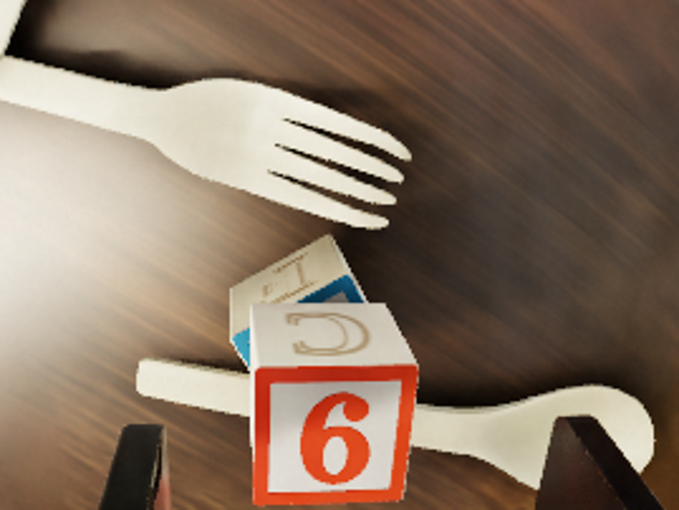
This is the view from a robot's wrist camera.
The scene depth at the spot at (155, 493) is 9 centimetres.
Looking through the camera, the fork @ (241, 135) is about 17 centimetres away.
The Euclidean distance from the fork @ (241, 135) to the block @ (309, 367) measures 7 centimetres.
The block @ (309, 367) is at a depth of 13 centimetres.
